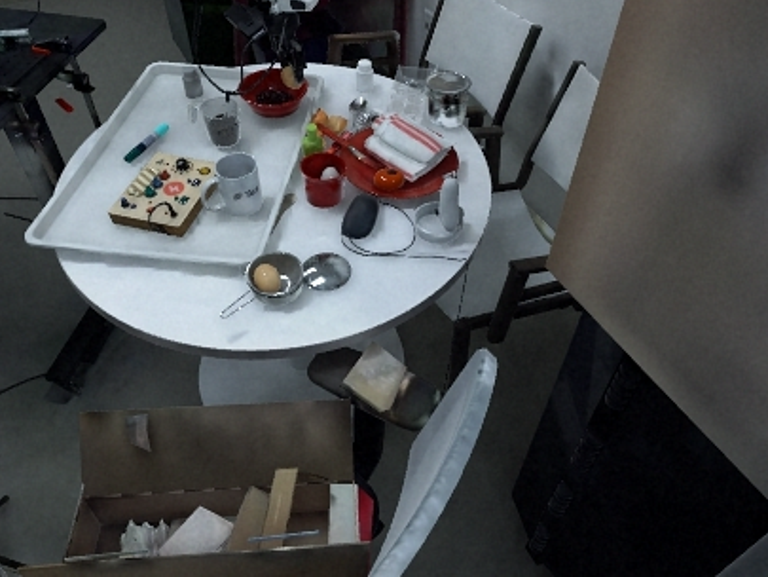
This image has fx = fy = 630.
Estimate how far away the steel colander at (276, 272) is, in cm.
110.0
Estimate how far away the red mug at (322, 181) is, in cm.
128.2
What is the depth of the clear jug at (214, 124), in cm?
137.8
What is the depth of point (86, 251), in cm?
115.2
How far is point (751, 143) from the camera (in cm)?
55.6
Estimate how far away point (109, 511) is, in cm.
103.8
